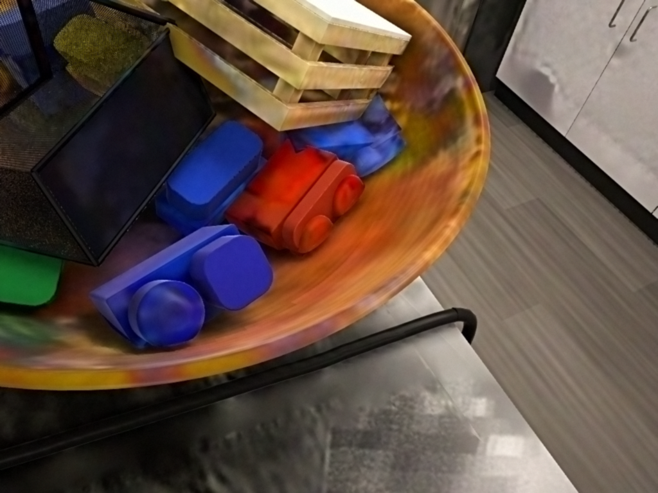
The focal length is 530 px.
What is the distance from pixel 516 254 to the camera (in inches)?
65.21

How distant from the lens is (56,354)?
0.634 feet

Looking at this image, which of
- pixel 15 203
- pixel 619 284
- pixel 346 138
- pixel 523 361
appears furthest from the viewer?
pixel 619 284

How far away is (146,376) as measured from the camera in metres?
0.164

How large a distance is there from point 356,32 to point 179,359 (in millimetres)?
177

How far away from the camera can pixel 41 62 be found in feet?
0.867

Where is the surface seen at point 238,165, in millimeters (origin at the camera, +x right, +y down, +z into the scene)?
(-49, -44, 286)

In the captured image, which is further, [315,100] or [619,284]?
[619,284]

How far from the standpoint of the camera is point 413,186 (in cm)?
28.1

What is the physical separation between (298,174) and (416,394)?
13.6 centimetres

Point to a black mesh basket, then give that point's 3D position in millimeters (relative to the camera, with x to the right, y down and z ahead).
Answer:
[176,99], at (-79, -76, 272)

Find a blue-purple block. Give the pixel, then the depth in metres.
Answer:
(195, 281), 0.223 metres

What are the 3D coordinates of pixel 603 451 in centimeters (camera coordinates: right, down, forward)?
(66.9, 50.0, 128.4)

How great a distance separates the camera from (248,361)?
0.171m

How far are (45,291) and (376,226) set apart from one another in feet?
0.517

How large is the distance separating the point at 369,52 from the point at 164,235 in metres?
0.156

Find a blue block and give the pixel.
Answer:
[201, 172]

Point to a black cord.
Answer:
(94, 432)

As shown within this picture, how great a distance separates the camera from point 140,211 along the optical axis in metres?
0.245

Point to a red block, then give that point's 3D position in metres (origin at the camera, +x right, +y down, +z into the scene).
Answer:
[305,190], at (-0.013, -0.031, 0.291)

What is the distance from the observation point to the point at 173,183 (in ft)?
0.889

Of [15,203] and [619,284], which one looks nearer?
[15,203]
